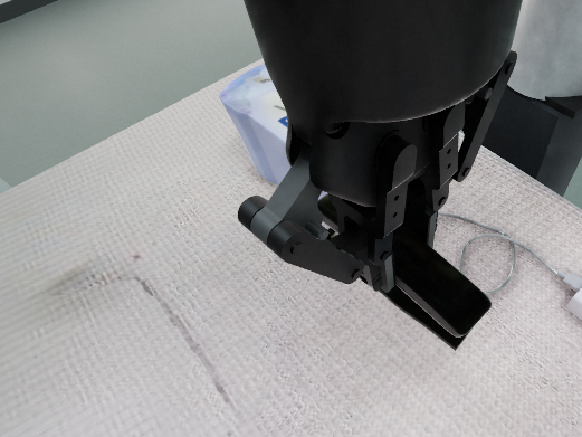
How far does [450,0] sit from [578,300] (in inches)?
13.51

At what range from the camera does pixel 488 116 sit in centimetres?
17.4

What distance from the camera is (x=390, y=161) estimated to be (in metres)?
0.131

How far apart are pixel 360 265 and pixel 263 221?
0.055 meters

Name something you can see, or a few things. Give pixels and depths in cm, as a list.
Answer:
- black stapler [430,292]: 19.2 cm

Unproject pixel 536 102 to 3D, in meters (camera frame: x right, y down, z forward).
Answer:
(0.352, -0.161, 0.530)

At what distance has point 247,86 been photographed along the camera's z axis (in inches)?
19.88

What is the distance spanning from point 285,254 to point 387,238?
0.200 ft

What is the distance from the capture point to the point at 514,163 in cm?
60.9

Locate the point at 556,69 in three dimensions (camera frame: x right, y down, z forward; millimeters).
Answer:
(355, -193, 497)

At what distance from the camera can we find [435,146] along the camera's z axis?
15.1cm

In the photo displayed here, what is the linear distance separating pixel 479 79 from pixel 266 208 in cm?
7.5

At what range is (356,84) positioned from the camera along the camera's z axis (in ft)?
0.328

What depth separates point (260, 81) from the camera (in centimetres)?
50.7

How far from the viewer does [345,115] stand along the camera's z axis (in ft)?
0.356
